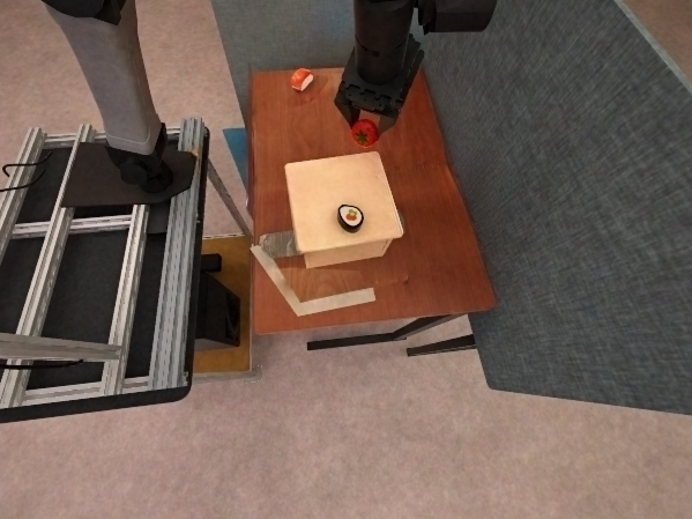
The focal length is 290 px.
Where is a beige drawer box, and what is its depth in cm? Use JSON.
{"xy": [322, 195], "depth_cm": 44.1}
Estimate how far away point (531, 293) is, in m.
0.41
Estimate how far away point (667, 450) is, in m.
1.00
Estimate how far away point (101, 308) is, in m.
0.49
